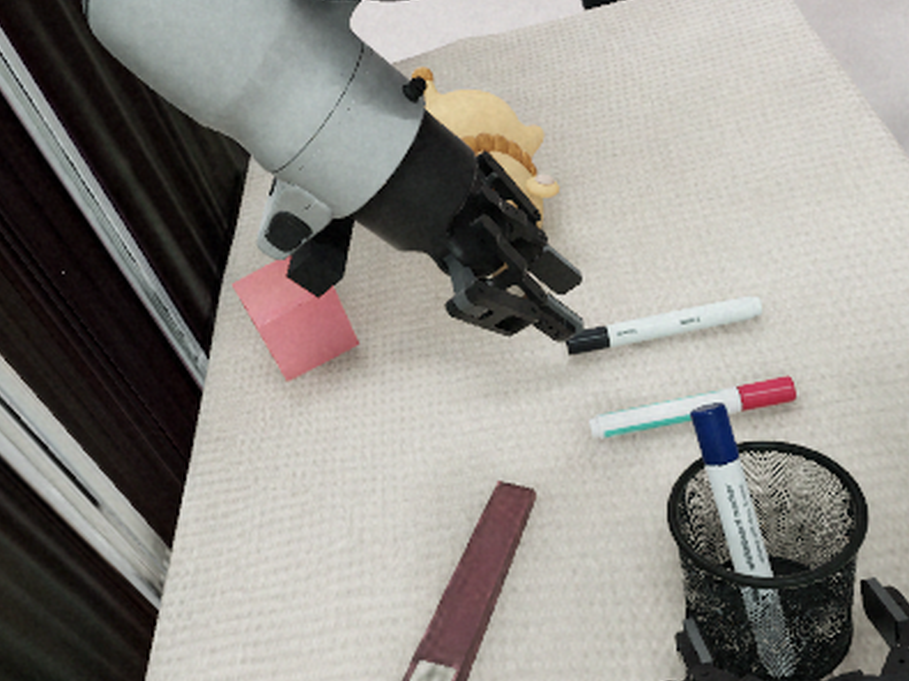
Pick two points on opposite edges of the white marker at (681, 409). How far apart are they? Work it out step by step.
Physical span ≈ 9.9 cm
Opposite edges: (591, 428), (740, 398)
Apparent span = √((740 - 591)² + (428 - 398)²) = 152 px
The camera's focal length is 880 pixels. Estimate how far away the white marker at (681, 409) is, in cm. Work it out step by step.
Distance = focal length × physical span / apparent span = 880 × 9.9 / 152 = 57.3 cm
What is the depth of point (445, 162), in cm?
49.2
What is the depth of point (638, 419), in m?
0.598
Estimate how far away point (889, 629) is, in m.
0.415
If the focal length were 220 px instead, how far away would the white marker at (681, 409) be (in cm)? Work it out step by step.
Distance = focal length × physical span / apparent span = 220 × 9.9 / 152 = 14.3 cm
